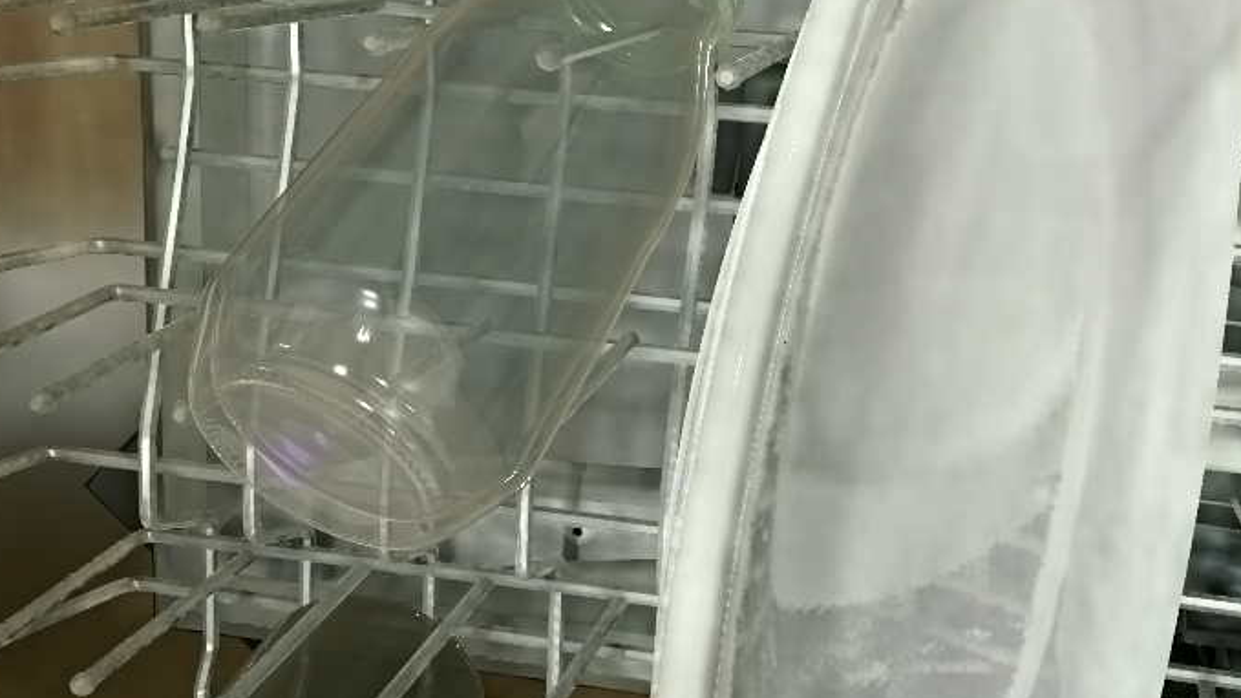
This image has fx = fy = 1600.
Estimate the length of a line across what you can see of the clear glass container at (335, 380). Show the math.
Physical size ≈ 6.9 cm
Edge pixels: (363, 102), (617, 317)
Size in the image = √((617 − 363)² + (317 − 102)²) = 333 px
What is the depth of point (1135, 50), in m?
0.234
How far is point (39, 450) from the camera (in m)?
0.467
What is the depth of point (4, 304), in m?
1.168
